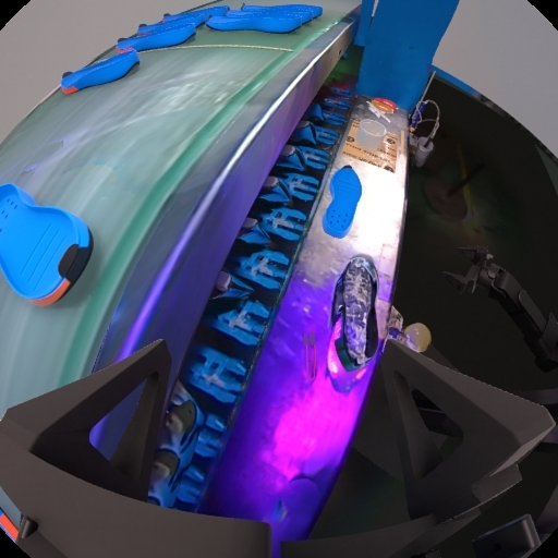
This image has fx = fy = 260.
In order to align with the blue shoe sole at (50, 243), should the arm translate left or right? Pretty sure it's left.
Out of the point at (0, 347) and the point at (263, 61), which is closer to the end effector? The nearer one: the point at (0, 347).
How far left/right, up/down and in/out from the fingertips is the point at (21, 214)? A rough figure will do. I'd say 27 centimeters left, 6 centimeters up and 10 centimeters forward.
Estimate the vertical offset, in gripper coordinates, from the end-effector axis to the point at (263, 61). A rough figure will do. The TCP, moving up or down in gripper coordinates to center on the point at (263, 61), needs to go 24 centimeters up.
